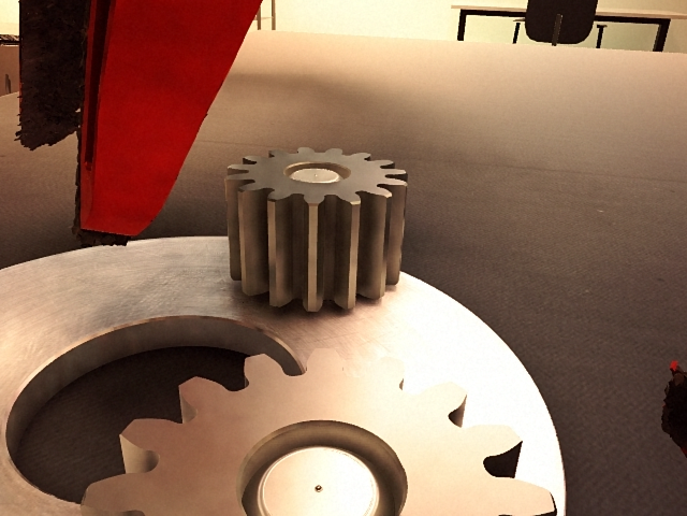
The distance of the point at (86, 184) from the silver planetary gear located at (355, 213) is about 0.05 metres.
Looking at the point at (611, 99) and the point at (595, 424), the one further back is the point at (611, 99).
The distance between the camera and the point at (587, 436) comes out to 0.11 metres.
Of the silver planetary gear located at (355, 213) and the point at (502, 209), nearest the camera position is the silver planetary gear located at (355, 213).
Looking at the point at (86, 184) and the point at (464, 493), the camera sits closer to the point at (464, 493).
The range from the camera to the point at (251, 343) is 0.13 metres.
